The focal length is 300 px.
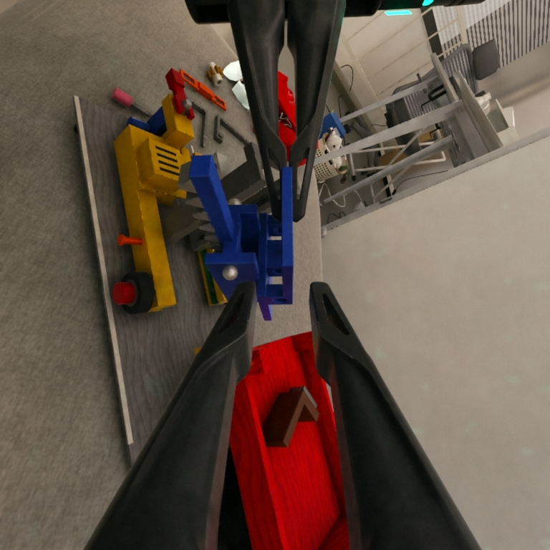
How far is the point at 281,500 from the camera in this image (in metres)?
0.17

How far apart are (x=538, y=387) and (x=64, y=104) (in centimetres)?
68.6

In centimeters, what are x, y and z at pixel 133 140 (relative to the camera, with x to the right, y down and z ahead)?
(-10.7, -10.2, 22.8)

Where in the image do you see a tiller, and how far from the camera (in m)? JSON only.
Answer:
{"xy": [177, 81], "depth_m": 0.253}

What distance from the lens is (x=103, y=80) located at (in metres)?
0.29

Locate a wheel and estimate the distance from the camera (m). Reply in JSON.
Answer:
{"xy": [132, 293], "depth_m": 0.200}

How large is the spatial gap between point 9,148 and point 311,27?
0.753 feet

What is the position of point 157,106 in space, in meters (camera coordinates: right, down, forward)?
(-0.130, -0.187, 0.333)

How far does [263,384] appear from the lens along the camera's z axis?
188 mm

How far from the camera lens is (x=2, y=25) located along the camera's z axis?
0.27 m

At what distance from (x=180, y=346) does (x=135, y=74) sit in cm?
29.9

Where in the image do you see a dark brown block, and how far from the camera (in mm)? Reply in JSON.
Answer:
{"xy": [283, 404], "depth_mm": 182}

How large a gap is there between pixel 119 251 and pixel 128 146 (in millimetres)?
81

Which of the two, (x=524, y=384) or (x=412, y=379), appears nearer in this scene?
(x=524, y=384)

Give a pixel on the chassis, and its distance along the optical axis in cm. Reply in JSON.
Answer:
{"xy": [147, 176], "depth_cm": 22.1}

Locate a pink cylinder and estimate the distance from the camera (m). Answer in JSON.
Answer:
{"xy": [116, 92], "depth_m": 0.286}

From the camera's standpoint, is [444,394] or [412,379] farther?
[412,379]

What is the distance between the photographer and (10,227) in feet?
0.64

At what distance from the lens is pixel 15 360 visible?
173mm

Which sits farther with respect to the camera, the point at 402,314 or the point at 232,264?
the point at 402,314

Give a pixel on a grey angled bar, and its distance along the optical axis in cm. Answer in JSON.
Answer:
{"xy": [199, 109], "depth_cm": 38.1}

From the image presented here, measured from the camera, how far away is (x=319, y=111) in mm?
112

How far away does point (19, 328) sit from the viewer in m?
0.18
